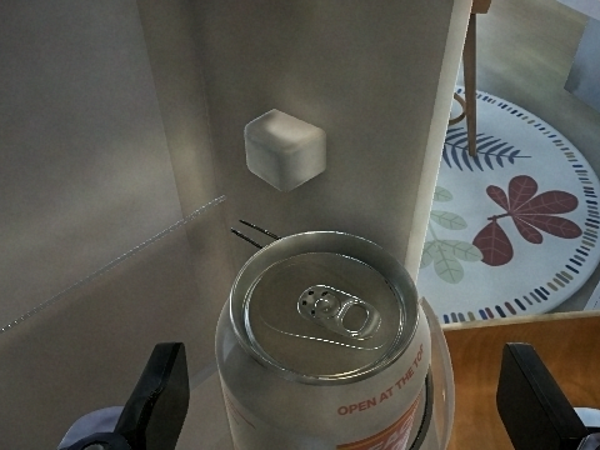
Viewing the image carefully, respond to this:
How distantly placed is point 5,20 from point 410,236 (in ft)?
0.42

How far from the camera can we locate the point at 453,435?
2.451ft

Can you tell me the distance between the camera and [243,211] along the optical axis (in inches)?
8.70

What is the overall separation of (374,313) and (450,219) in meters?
1.85

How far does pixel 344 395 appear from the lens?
139 mm

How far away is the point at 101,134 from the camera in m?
0.18

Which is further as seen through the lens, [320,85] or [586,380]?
[586,380]

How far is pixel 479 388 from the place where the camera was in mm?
784

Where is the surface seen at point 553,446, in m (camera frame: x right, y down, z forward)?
(0.054, 0.047, 0.113)

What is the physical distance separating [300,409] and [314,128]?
0.08m

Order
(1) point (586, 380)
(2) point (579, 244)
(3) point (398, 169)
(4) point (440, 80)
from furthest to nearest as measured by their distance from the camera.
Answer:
(2) point (579, 244), (1) point (586, 380), (3) point (398, 169), (4) point (440, 80)

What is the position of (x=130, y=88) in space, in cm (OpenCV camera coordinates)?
(-5.4, -4.4, 17.6)

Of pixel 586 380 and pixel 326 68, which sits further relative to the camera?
pixel 586 380

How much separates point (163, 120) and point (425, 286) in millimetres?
1593

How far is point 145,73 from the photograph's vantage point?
0.18m

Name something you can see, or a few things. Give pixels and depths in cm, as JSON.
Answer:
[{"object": "drink can", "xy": [325, 314], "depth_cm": 15.5}]

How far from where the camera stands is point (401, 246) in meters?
0.17

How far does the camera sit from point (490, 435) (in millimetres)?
750
